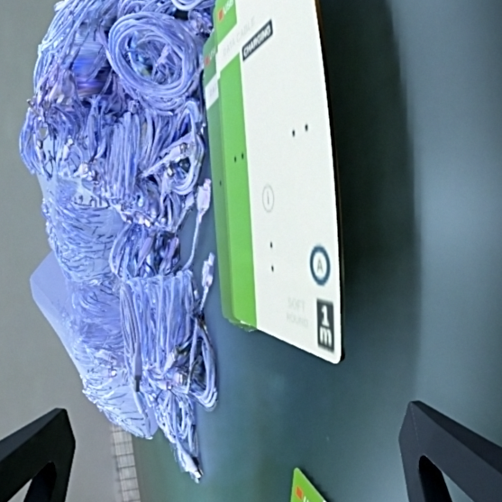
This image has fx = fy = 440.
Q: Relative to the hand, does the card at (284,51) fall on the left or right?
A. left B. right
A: B. right
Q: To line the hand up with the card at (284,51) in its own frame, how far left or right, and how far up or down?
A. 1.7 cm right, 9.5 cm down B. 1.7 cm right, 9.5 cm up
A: B. 1.7 cm right, 9.5 cm up
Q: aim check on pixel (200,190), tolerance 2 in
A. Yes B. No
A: A. Yes
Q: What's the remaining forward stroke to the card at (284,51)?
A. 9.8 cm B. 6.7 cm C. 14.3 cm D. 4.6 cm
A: A. 9.8 cm
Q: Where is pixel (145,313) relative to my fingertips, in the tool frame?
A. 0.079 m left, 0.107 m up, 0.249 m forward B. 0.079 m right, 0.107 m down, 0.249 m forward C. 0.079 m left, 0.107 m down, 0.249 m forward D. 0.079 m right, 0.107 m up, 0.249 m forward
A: C. 0.079 m left, 0.107 m down, 0.249 m forward
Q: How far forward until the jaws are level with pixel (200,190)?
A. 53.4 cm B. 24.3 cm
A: B. 24.3 cm
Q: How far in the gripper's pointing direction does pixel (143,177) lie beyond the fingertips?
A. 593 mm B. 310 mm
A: B. 310 mm
